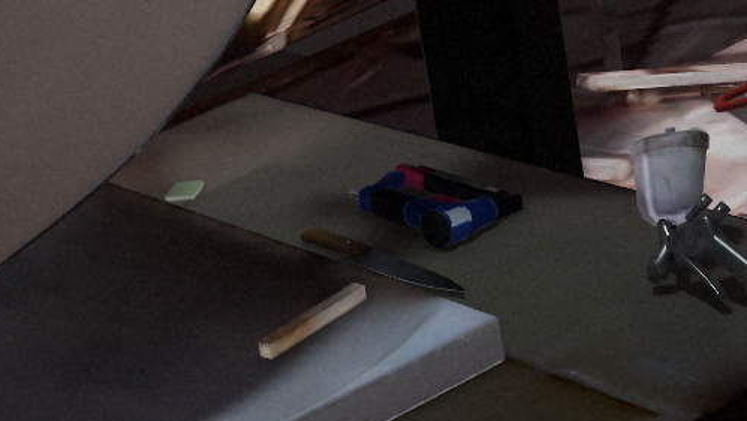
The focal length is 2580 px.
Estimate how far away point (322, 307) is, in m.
2.828
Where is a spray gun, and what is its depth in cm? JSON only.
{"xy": [677, 195], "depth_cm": 287.2}
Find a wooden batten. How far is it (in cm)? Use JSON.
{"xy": [327, 315], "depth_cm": 282.6}
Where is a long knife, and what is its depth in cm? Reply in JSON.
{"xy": [367, 256], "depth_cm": 309.2}
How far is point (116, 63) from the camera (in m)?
2.635
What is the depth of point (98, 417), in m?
2.703
